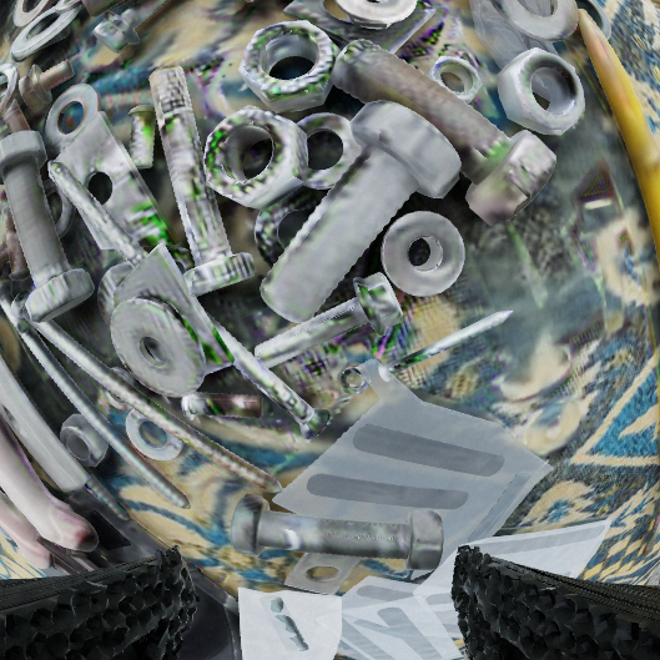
| lateral correction for the pliers | Left. |
| Image vertical correction to aim the jaws at the pliers | Up. |
| the dark grey bolt @ (303,530) lateral offset from jaws | Left by 5 mm. |
| the dark grey bolt @ (303,530) height off gripper centerline, wrist view | Up by 8 mm. |
| point (554,354) horizontal side vs hand | Right. |
| the pliers range from camera | 72 mm. |
| point (554,354) along-axis offset from fingertips | 11 mm. |
| point (184,655) side relative to gripper (left/right) | Left. |
